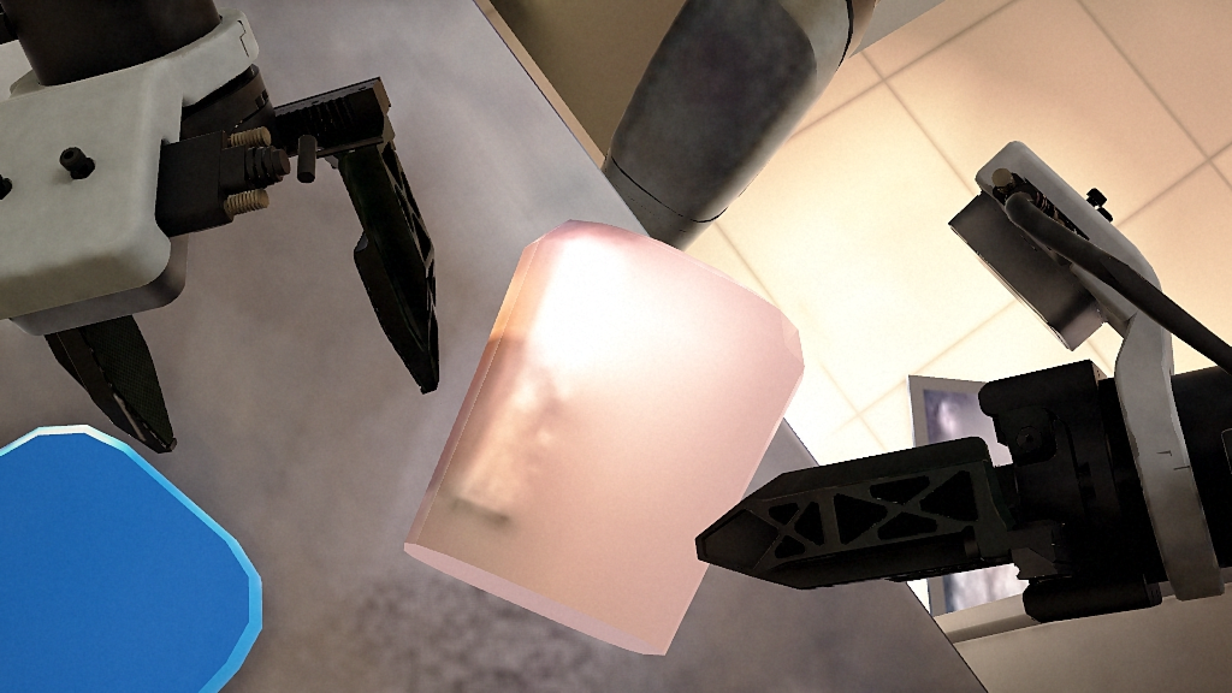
<question>How far should the jaws open to grab the pale pink food box located at (564, 424)?</question>
<answer>About 9.5 centimeters.</answer>
<question>Please tell me the depth of the pale pink food box located at (564, 424) as seen from the camera.</question>
<answer>About 40.9 centimeters.</answer>
